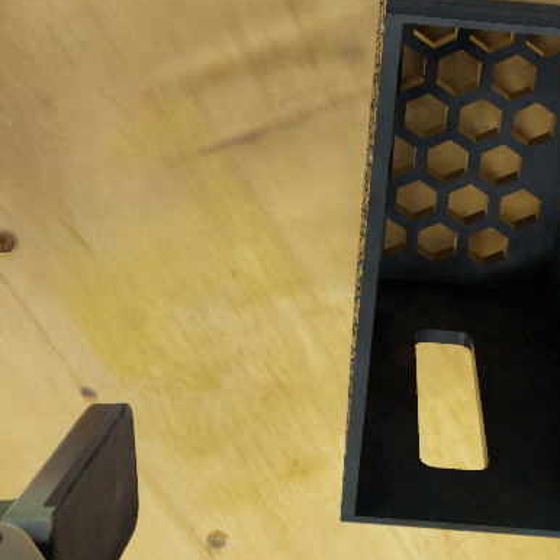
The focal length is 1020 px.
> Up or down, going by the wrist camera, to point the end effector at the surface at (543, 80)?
Up.
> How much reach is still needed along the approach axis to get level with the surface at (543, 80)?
18.2 cm.
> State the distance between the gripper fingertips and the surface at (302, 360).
22.7 cm.
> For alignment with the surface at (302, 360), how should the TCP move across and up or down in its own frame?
2.6 cm to the left, 6.6 cm down.
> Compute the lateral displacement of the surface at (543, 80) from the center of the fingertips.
5.6 cm to the right.
